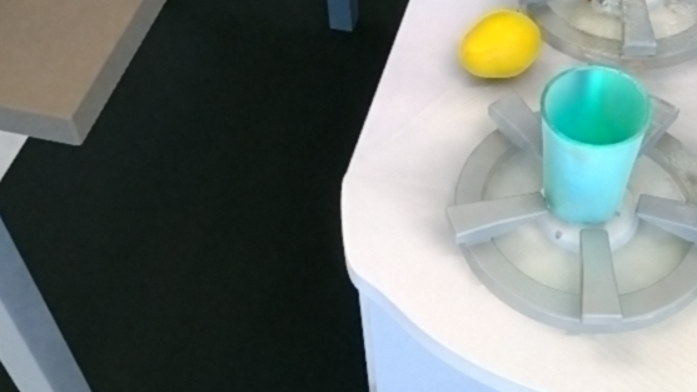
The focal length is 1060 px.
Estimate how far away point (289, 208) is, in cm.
115.7
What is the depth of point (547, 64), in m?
0.600
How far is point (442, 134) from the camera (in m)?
0.569
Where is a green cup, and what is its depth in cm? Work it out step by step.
Position in the image: (600, 100)
Edges: (595, 66), (595, 222)
Apparent span = 222 - 66 = 156 px
Physical span: about 7.5 cm
Distance = focal length * physical span / apparent span = 1060 * 7.5 / 156 = 51.0 cm
